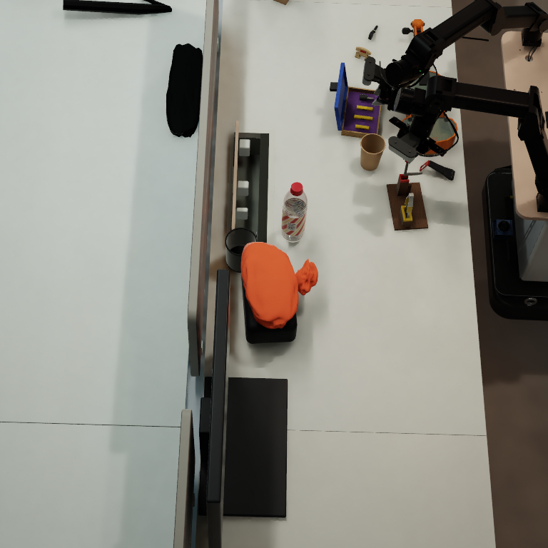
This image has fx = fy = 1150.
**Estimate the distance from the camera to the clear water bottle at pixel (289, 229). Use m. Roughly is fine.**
3.1 m.

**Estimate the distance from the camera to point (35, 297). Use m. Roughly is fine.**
3.0 m.

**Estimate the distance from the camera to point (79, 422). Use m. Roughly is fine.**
2.8 m.

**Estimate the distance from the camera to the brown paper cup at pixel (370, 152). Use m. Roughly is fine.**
3.3 m.

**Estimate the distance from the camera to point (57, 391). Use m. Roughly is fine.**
2.9 m.

